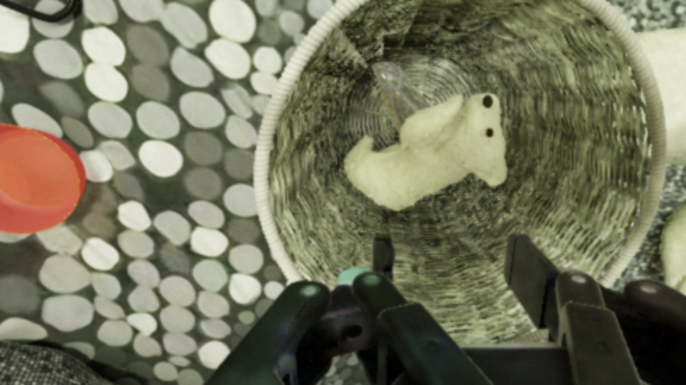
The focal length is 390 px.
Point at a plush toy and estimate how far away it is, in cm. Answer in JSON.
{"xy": [461, 146], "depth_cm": 38.7}
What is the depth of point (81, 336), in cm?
52.6
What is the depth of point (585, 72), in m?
0.288
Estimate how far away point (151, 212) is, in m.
0.492
